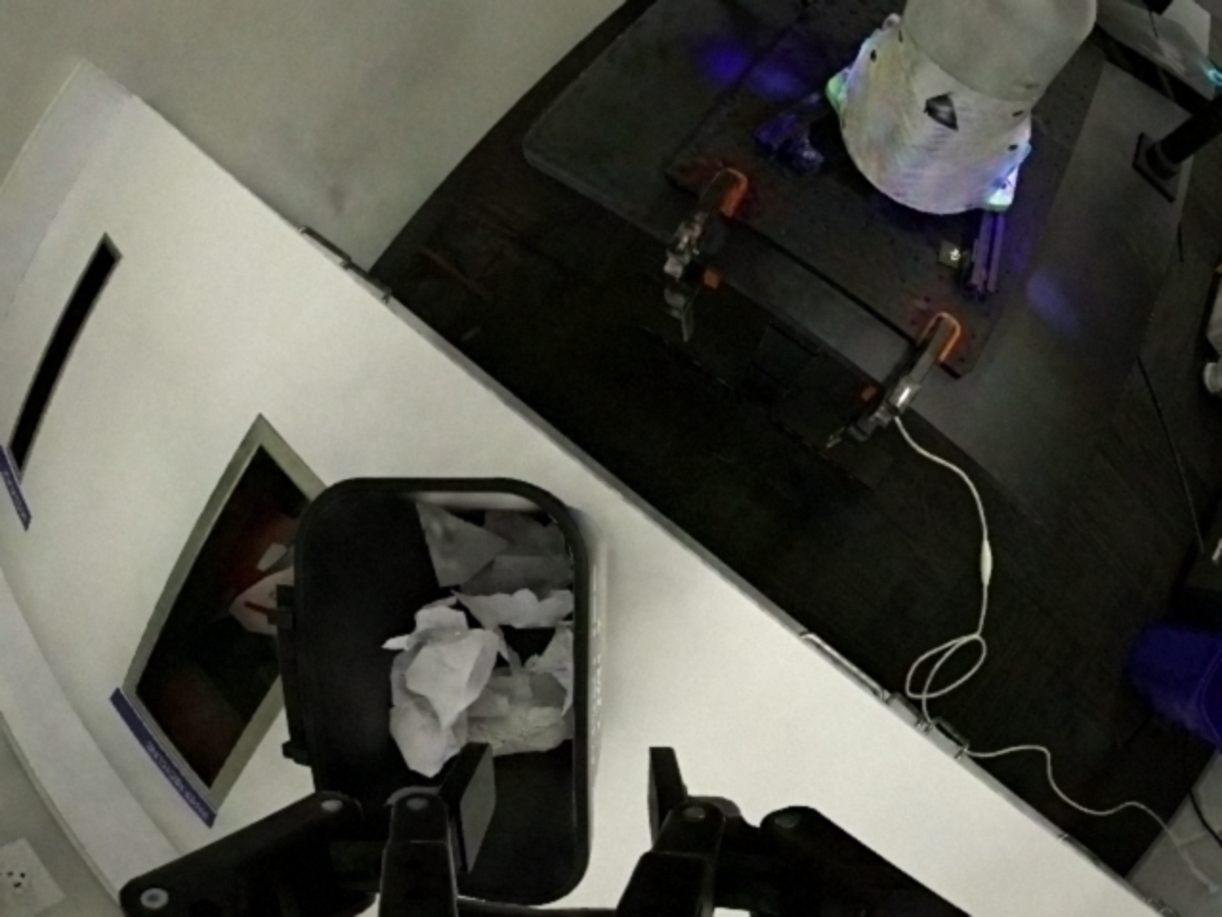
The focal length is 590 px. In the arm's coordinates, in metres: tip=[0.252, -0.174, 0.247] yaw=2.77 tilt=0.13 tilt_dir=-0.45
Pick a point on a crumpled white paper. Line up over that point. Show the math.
Crumpled white paper: pixel (491, 616)
Going straight down, the gripper lands at: (635, 619)
Gap right in the image ≈ -0.073 m
Gap up in the image ≈ 0.013 m
Image right, in the arm's axes = (cos(yaw), sin(yaw)) = (cos(2.77), sin(2.77)) = (-0.932, 0.363)
Image up, in the arm's axes = (-sin(yaw), cos(yaw)) = (-0.363, -0.932)
Move = gap right * image right + gap up * image up = -0.073 * (-0.932, 0.363) + 0.013 * (-0.363, -0.932) = (0.063, -0.039) m
New position = tip + move = (0.252, -0.174) + (0.063, -0.039) = (0.315, -0.213) m
Distance to move = sqrt(0.063^2 + (-0.039)^2) = 0.074 m
Lined up before the move (within 0.02 m)? 0.074 >= 0.02, so no
